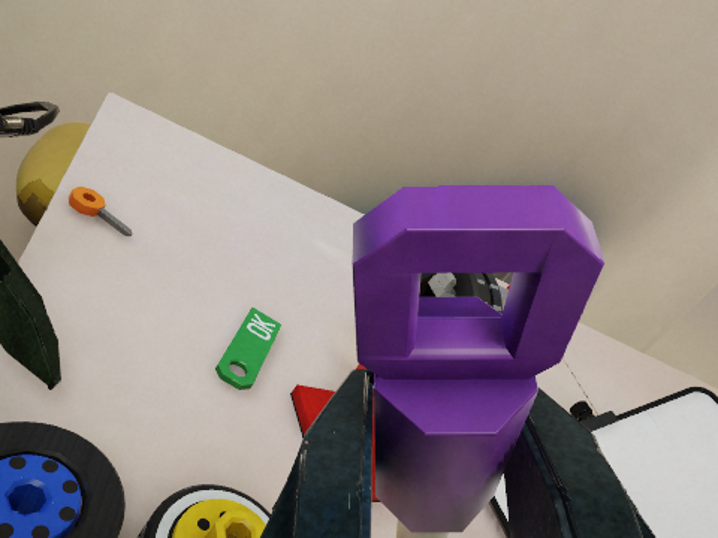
What's the distance from my viewpoint to the blue hub near (20,495)?
(A) 51 centimeters (B) 24 centimeters (C) 11 centimeters
B
The purple looped handle near (440,477) and the point at (63,130): distance?
(A) 123 centimeters (B) 242 centimeters
A
Report the depth difference of the green tag near (255,342) with respect to the purple looped handle near (440,477).
(A) 52 centimeters (B) 120 centimeters (C) 35 centimeters (D) 79 centimeters
C
What's the range from the camera to the ring pin near (90,202)?
(A) 24 centimeters (B) 7 centimeters (C) 44 centimeters (D) 13 centimeters
C
camera to the point at (126,120) distance pls
(A) 213 centimeters (B) 112 centimeters (C) 402 centimeters (D) 59 centimeters
D
Which one's nearer, the point at (180,159) or the point at (682,477)?
(A) the point at (180,159) (B) the point at (682,477)
B
